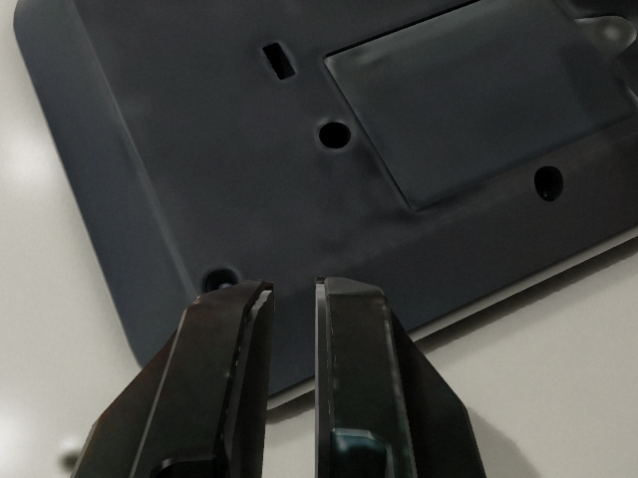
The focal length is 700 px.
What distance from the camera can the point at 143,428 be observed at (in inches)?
2.90

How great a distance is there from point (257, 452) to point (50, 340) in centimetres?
8.7

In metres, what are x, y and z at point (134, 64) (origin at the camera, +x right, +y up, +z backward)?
(-0.043, 0.041, -0.164)

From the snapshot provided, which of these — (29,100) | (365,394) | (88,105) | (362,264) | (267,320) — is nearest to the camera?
(365,394)

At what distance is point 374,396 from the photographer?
66 millimetres

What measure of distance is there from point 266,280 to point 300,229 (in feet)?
0.043

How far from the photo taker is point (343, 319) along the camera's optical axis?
0.260ft

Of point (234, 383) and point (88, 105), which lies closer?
point (234, 383)

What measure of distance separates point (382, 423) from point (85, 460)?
1.18 inches

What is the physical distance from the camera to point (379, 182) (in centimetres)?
15.0

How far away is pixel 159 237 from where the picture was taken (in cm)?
14.6

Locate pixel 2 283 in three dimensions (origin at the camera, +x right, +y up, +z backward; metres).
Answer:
(-0.073, -0.010, -0.164)

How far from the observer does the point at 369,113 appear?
0.517ft

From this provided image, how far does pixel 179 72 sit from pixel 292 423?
8.3cm

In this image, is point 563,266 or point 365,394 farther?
point 563,266

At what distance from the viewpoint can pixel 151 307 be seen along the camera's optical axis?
145mm

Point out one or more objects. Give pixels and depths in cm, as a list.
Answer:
- grey battery cover [535,90]: 16.0 cm

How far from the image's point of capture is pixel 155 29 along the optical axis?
0.168 m
